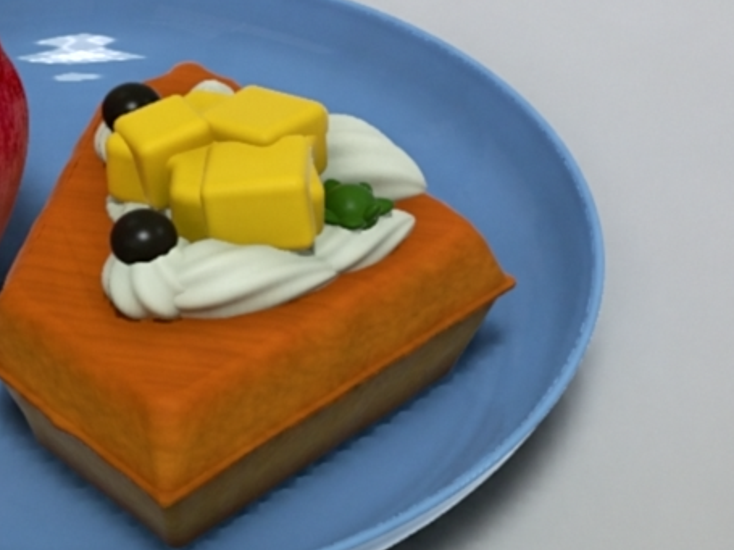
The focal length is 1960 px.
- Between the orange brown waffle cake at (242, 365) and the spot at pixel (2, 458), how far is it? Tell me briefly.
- Looks like 5.8 centimetres.
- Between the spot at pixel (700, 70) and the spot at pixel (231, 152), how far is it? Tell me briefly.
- Looks like 17.7 centimetres.
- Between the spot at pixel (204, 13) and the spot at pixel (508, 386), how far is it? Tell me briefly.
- Looks like 13.2 centimetres.
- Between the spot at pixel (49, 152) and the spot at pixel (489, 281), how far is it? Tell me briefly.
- Looks like 12.2 centimetres.
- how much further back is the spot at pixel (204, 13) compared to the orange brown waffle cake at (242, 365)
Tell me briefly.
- 12.7 centimetres, approximately.
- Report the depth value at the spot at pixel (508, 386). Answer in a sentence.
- The spot at pixel (508, 386) sits about 36.2 centimetres away.
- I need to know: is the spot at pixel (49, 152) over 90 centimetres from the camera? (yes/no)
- No.
